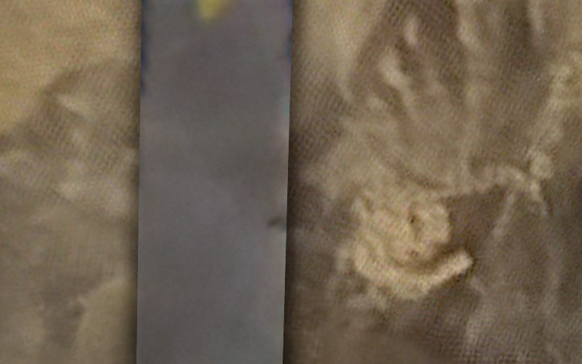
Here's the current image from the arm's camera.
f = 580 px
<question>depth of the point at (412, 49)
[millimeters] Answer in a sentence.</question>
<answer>The point at (412, 49) sits 147 mm from the camera.</answer>
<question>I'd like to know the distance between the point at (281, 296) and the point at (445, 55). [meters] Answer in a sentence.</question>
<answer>The point at (281, 296) and the point at (445, 55) are 0.074 m apart.</answer>
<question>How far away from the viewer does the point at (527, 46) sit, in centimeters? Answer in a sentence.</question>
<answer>In this image, the depth of the point at (527, 46) is roughly 14.9 cm.</answer>
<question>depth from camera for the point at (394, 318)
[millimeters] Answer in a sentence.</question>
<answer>From where the picture was taken, the point at (394, 318) is about 152 mm away.</answer>
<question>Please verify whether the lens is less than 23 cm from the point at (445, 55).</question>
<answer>Yes.</answer>
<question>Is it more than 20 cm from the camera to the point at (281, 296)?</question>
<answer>No.</answer>
